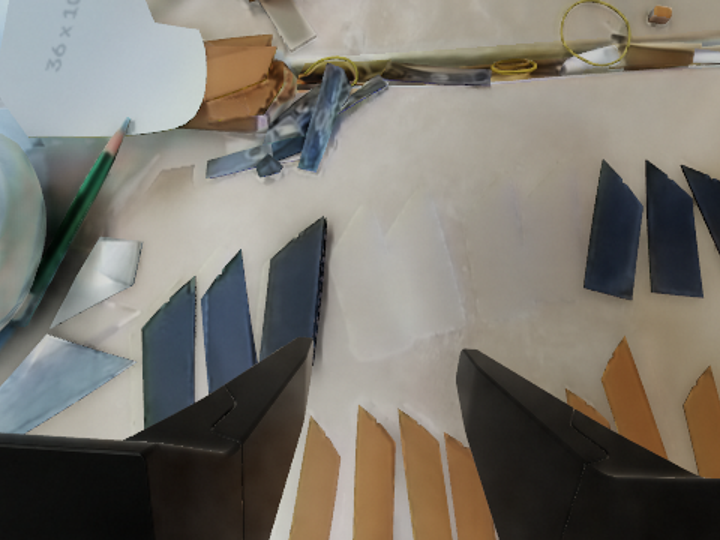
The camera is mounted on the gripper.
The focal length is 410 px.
> What's the camera's distance to the green brush at (x=60, y=236), in mm?
187 mm.
> What's the 3D distance the green brush at (x=60, y=236) to point (x=149, y=110), in mm?
70 mm.
> Checking: how far is point (x=719, y=39) from my camera right now, in mm?
221 mm.
> Tell me how far into the scene point (x=149, y=110) sits, measured from the camera. Report lengths in mm.
188 mm.
> please estimate depth for point (x=386, y=332)
Report lengths in mm.
192 mm.
